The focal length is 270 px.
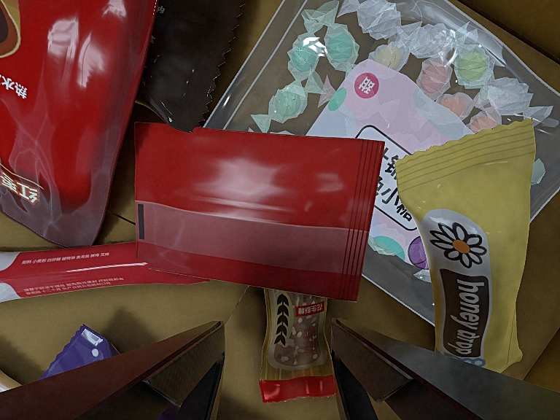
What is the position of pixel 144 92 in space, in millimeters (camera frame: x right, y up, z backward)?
(-43, 37, -85)

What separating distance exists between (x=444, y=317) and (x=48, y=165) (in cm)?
14.5

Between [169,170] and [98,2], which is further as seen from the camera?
[169,170]

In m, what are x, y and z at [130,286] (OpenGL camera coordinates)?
(-0.063, -0.032, -0.114)

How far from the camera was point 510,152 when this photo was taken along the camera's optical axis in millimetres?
72

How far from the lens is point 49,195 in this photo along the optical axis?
10.0cm

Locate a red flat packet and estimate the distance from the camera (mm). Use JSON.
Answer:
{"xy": [197, 192], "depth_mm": 91}

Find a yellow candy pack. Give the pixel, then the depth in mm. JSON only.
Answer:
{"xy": [472, 308], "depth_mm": 81}

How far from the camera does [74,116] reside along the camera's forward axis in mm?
84

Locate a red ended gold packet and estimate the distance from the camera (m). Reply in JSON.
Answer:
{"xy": [302, 321], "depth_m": 0.098}

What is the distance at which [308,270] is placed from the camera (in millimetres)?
92

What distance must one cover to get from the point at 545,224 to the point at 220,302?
0.134 meters

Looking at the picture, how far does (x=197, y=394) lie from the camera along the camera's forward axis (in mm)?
80

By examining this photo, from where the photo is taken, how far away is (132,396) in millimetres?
41

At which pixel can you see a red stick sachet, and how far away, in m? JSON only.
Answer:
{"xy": [68, 275], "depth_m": 0.103}

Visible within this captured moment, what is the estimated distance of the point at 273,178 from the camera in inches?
3.35

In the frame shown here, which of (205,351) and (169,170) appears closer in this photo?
(205,351)

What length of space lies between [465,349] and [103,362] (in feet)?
0.361

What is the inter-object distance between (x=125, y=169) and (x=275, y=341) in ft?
0.291

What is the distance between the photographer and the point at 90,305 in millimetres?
115
